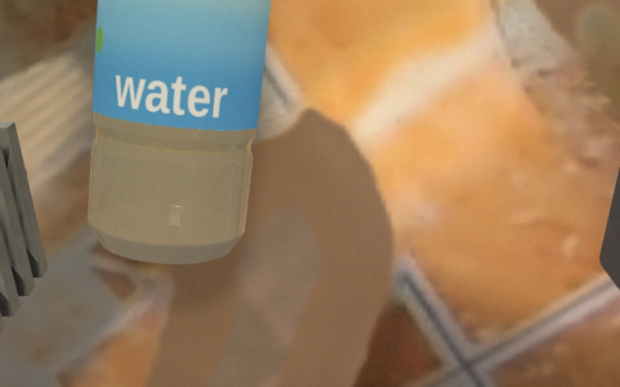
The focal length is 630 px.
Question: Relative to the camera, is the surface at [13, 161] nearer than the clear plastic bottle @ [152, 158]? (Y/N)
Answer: Y

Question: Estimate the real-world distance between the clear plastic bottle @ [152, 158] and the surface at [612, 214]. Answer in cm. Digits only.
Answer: 15.5

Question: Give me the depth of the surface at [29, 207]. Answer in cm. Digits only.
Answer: 7.6

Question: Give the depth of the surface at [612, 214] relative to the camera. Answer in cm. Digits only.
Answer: 7.5

